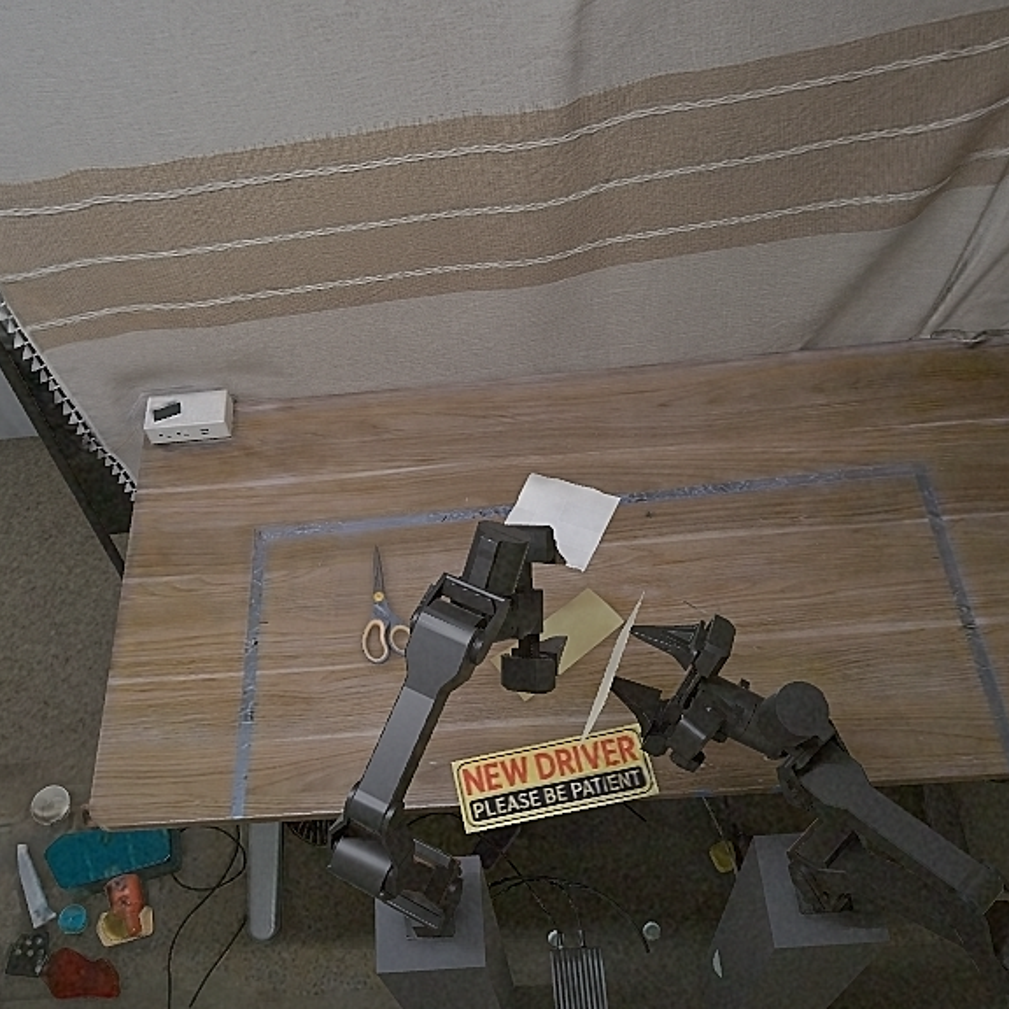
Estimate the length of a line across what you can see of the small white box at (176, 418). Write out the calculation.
Physical size ≈ 14.6 cm
Edge pixels: (145, 421), (232, 413)
Size in the image = sqrt((232 - 145)^2 + (421 - 413)^2) = 87 px
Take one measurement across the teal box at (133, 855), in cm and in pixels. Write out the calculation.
Physical size ≈ 26.8 cm
Edge pixels: (51, 869), (182, 847)
Size in the image = sqrt((182 - 51)^2 + (869 - 847)^2) = 133 px
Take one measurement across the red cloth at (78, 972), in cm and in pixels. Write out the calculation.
Physical size ≈ 15.6 cm
Edge pixels: (40, 974), (117, 971)
Size in the image = sqrt((117 - 40)^2 + (974 - 971)^2) = 77 px
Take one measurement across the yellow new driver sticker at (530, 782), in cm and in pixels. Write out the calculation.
Physical size ≈ 26.4 cm
Edge pixels: (459, 797), (648, 758)
Size in the image = sqrt((648 - 459)^2 + (797 - 758)^2) = 193 px
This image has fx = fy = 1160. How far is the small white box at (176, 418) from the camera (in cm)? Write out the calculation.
Depth = focal length * physical size / size in the image = 1160 * 14.6 / 87 = 194.7 cm
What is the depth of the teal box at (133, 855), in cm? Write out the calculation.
Depth = focal length * physical size / size in the image = 1160 * 26.8 / 133 = 233.7 cm
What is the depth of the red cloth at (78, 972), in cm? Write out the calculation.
Depth = focal length * physical size / size in the image = 1160 * 15.6 / 77 = 235.0 cm
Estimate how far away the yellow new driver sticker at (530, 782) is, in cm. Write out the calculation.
Depth = focal length * physical size / size in the image = 1160 * 26.4 / 193 = 158.7 cm
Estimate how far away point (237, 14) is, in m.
1.375
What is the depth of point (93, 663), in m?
2.760
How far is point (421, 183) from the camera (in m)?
1.605
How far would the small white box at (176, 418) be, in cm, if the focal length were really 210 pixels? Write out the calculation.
Depth = focal length * physical size / size in the image = 210 * 14.6 / 87 = 35.2 cm
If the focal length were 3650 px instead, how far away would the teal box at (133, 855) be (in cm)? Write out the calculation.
Depth = focal length * physical size / size in the image = 3650 * 26.8 / 133 = 735.5 cm
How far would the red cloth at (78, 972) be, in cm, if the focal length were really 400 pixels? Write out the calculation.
Depth = focal length * physical size / size in the image = 400 * 15.6 / 77 = 81.0 cm
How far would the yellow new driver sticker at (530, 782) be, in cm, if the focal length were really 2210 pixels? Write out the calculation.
Depth = focal length * physical size / size in the image = 2210 * 26.4 / 193 = 302.3 cm
